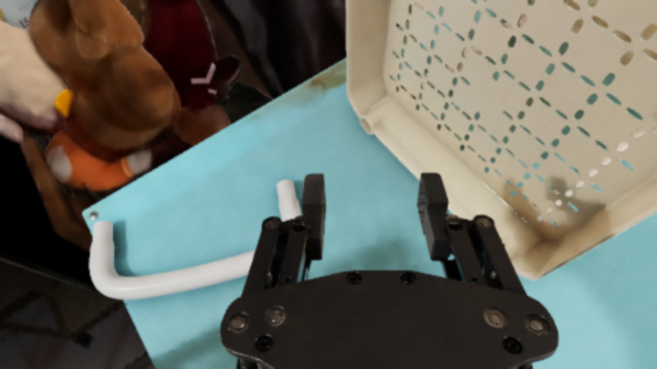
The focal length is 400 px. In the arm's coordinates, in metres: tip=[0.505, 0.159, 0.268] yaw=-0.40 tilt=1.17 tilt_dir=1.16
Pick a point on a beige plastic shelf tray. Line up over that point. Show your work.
Beige plastic shelf tray: at (630, 194)
Going straight down, the gripper lands at: (359, 296)
Error right in the image ≈ 0.172 m
Error up in the image ≈ 0.041 m
Image right, in the arm's axes = (cos(yaw), sin(yaw)) = (cos(-0.40), sin(-0.40)) = (0.921, -0.389)
Image up, in the arm's axes = (-sin(yaw), cos(yaw)) = (0.389, 0.921)
Move = error right × image right + error up × image up = 0.172 × (0.921, -0.389) + 0.041 × (0.389, 0.921) = (0.174, -0.029) m
Target = tip + move = (0.505, 0.159) + (0.174, -0.029) = (0.679, 0.130) m
Length of the move = √(0.174² + (-0.029)²) = 0.176 m
Lined up before moving (within 0.02 m)? 0.176 ≥ 0.02, so no
